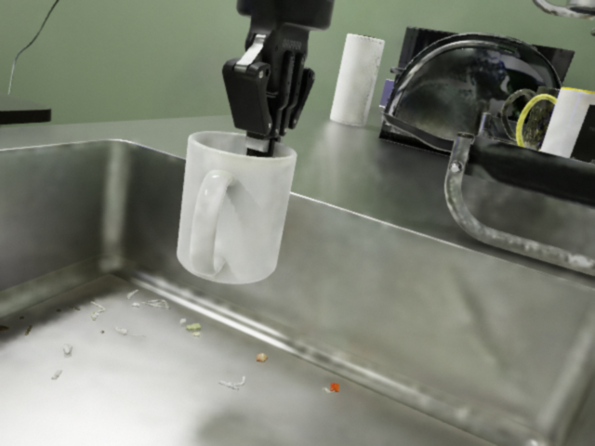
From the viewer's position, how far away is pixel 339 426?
43.3cm

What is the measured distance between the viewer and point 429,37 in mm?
1199

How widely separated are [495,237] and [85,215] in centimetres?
44.3

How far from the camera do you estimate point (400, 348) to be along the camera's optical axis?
483mm

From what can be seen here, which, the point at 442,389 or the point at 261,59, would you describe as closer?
the point at 261,59

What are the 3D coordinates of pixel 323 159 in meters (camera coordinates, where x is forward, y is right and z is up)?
(0.688, 0.036, 0.090)

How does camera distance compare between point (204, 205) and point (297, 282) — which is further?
point (297, 282)

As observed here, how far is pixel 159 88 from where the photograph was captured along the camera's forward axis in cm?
221.7

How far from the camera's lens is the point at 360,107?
1.100 meters

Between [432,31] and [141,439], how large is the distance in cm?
112.8

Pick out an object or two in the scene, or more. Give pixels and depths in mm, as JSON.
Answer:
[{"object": "paper towel roll", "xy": [356, 90], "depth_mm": 1085}, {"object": "white mug", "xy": [237, 203], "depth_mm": 350}]

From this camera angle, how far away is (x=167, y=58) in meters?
2.161

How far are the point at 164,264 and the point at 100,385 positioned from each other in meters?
0.187

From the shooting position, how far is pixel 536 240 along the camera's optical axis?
0.504 metres

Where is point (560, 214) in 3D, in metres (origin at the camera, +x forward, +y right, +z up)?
(0.645, 0.347, 0.012)

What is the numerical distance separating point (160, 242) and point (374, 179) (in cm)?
27.7

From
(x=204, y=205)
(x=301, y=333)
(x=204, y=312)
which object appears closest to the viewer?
(x=204, y=205)

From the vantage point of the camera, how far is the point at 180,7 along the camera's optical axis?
81.74 inches
